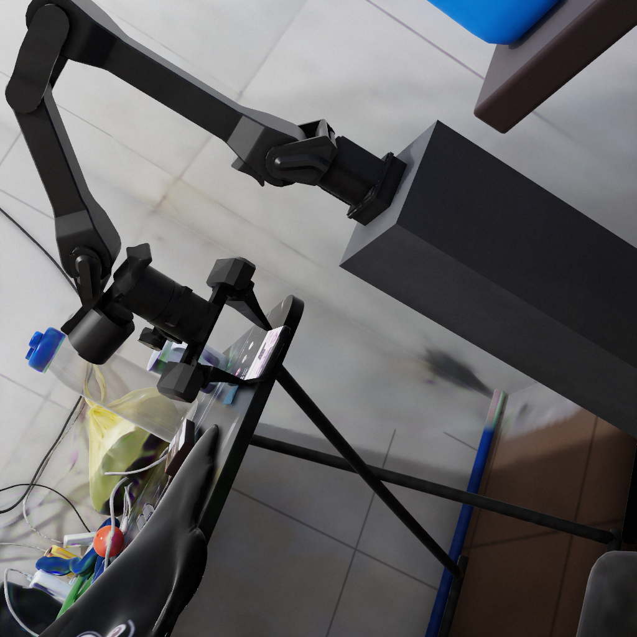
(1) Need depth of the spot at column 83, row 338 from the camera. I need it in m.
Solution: 1.05
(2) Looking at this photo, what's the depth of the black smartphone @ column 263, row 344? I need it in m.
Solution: 1.14
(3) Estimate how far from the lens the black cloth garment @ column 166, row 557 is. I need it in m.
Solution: 1.02
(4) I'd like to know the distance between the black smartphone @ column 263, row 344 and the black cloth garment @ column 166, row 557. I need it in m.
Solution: 0.28
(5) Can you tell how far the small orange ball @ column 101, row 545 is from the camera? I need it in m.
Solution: 1.32
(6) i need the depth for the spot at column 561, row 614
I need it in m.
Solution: 1.42
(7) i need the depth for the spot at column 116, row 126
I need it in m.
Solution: 1.59
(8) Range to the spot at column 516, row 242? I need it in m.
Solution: 0.98
